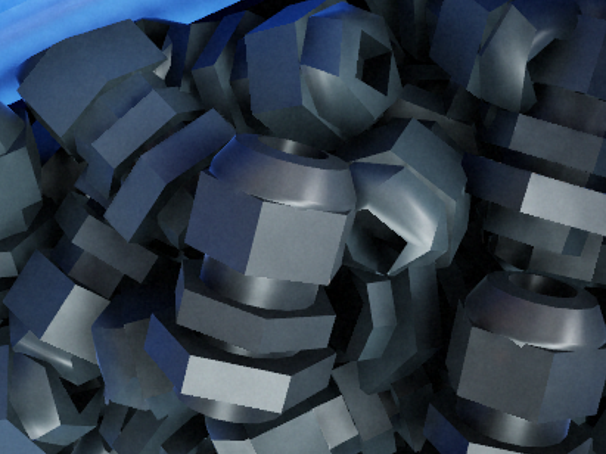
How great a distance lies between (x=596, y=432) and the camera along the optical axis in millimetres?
129

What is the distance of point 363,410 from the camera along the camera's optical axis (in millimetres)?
126

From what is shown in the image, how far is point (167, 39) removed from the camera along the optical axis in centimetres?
13.5

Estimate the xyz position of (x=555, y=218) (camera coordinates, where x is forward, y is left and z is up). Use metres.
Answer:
(0.110, -0.031, 0.001)

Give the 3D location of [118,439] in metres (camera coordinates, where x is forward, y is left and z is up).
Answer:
(0.140, 0.026, -0.031)

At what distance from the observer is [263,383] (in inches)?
4.38

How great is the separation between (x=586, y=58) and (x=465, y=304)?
0.03m

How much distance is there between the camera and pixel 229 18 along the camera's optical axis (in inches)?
5.22

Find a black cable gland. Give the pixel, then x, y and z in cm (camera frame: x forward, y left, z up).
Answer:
[524, 370], at (10.5, -2.6, -1.7)

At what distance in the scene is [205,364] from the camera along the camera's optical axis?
0.11 m

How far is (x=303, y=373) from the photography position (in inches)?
4.48

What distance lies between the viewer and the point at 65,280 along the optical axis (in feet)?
0.44
